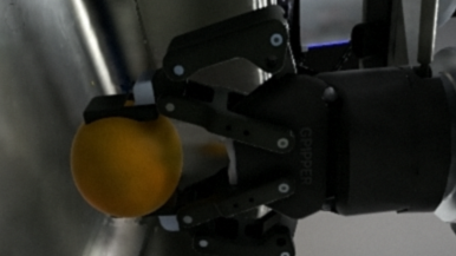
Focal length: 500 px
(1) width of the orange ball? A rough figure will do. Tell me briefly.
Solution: 6 cm or so.
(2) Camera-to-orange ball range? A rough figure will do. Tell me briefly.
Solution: Roughly 24 cm from the viewpoint.
